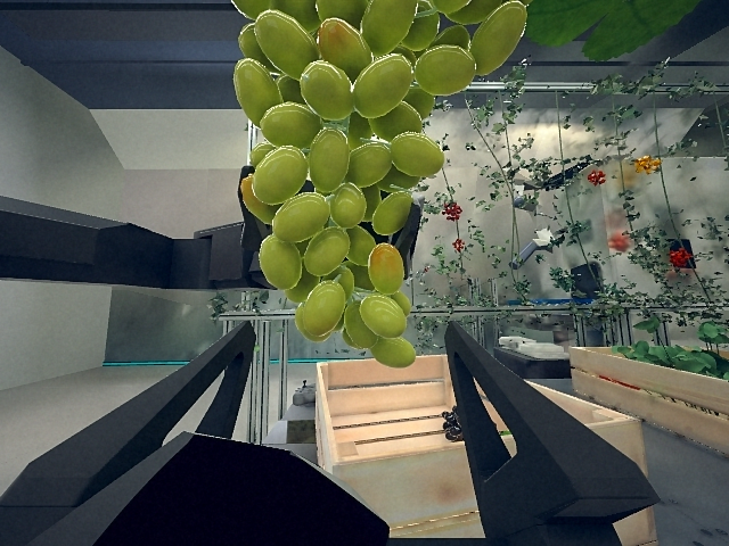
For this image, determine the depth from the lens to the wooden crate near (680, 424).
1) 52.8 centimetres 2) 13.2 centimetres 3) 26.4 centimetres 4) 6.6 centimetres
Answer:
1
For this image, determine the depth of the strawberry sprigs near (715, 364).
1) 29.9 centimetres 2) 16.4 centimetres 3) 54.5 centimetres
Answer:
3
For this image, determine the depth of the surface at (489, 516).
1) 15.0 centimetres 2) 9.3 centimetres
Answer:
2
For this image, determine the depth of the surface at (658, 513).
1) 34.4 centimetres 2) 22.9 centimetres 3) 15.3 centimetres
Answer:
1
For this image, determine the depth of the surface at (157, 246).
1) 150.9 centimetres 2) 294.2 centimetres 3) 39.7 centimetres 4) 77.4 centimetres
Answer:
3
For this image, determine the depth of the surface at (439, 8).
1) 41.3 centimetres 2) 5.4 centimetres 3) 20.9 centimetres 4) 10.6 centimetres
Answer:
4
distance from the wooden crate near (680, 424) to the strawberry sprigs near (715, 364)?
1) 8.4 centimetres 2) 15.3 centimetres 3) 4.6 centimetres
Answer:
2
